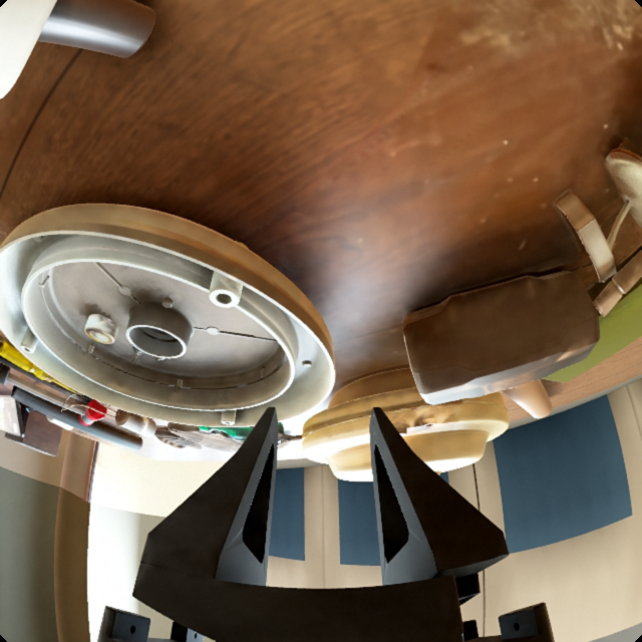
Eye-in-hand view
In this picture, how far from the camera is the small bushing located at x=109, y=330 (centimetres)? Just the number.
15.4

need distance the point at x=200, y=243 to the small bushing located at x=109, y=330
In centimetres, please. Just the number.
12.0

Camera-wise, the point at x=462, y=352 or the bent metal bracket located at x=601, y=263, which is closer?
bent metal bracket located at x=601, y=263

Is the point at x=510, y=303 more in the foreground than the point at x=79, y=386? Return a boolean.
True

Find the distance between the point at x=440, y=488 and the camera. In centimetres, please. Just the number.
7.1

